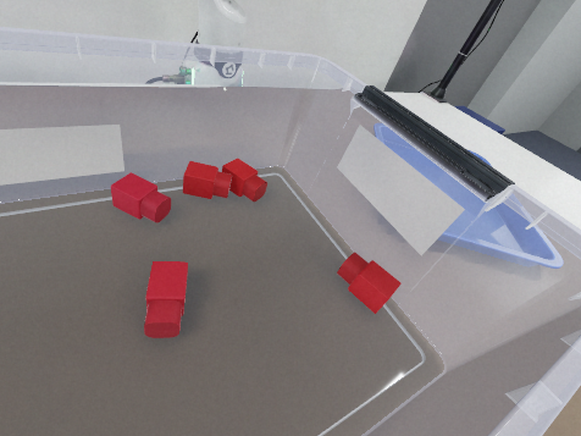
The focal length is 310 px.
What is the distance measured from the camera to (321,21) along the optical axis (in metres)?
1.335

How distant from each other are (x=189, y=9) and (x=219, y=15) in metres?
0.525

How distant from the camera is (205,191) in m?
0.383

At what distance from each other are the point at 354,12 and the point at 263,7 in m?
0.483

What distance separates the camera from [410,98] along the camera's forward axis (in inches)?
39.80

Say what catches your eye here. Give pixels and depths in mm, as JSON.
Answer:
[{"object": "red block", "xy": [162, 318], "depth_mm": 243}]

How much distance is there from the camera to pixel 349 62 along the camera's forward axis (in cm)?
159.1

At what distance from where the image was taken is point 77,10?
86.4cm

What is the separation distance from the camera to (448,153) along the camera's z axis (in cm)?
29.4

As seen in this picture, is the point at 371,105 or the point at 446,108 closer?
the point at 371,105

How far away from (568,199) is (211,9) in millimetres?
917

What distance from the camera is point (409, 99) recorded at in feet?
3.271

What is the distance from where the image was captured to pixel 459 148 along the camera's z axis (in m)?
0.292

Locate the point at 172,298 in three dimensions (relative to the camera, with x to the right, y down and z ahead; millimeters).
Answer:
(-101, 66, 255)

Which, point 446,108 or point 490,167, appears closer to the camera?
point 490,167

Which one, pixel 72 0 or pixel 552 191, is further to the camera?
pixel 72 0

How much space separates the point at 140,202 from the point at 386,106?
287 millimetres

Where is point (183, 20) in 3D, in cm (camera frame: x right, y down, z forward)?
(-39.4, -72.0, 103.9)
